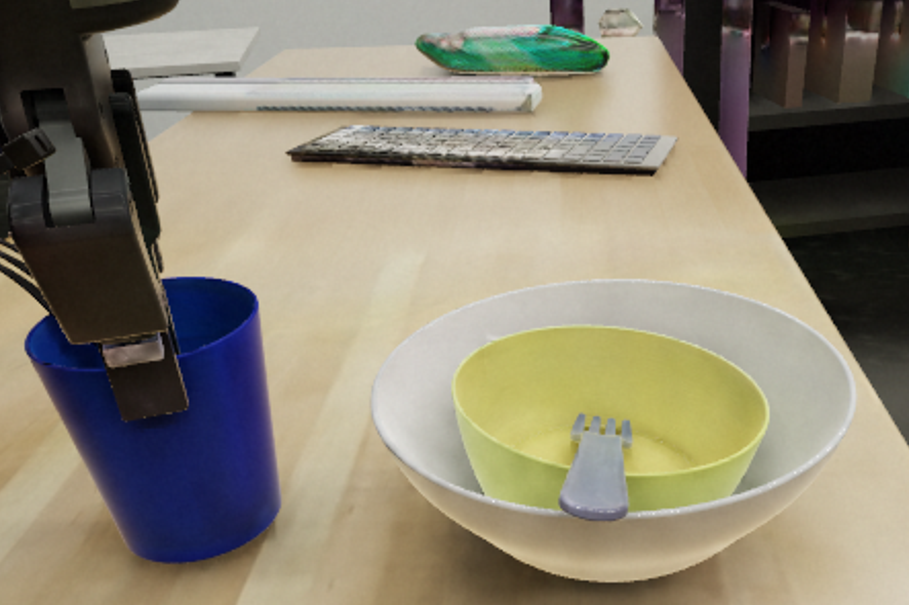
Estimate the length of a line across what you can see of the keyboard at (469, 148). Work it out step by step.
Actual size ~ 35.6 cm
Edge pixels: (301, 143), (666, 155)
Size in the image = sqrt((666 - 301)**2 + (155 - 143)**2) = 365 px
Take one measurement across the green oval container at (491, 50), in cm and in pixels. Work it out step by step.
Actual size ~ 25.6 cm
Edge pixels: (419, 50), (608, 50)
Size in the image = 608 - 419 = 189 px
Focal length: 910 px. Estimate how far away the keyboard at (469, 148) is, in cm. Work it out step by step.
Distance = focal length * actual size / size in the image = 910 * 35.6 / 365 = 88.8 cm
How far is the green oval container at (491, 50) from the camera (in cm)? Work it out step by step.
Distance = focal length * actual size / size in the image = 910 * 25.6 / 189 = 123.3 cm
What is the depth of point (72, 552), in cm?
37.9
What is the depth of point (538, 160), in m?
0.821
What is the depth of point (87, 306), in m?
0.253
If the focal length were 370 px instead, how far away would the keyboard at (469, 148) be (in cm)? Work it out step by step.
Distance = focal length * actual size / size in the image = 370 * 35.6 / 365 = 36.1 cm
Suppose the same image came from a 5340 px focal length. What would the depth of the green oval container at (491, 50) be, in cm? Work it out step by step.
Distance = focal length * actual size / size in the image = 5340 * 25.6 / 189 = 723.3 cm
